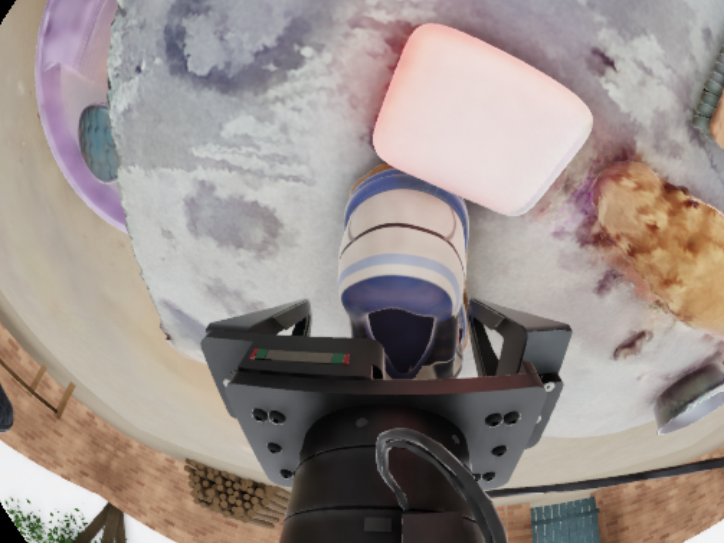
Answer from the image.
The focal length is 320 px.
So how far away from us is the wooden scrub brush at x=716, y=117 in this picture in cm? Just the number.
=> 7.1
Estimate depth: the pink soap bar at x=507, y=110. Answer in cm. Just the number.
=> 9.8
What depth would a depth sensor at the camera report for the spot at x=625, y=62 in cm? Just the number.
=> 8.7
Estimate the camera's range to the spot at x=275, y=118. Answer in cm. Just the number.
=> 14.2
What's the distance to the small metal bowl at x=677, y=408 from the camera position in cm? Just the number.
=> 23.2
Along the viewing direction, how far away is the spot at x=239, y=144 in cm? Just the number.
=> 15.3
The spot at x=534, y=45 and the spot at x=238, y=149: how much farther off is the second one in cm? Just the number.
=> 5.7
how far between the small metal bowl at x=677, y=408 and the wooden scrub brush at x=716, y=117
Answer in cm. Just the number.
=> 37.3
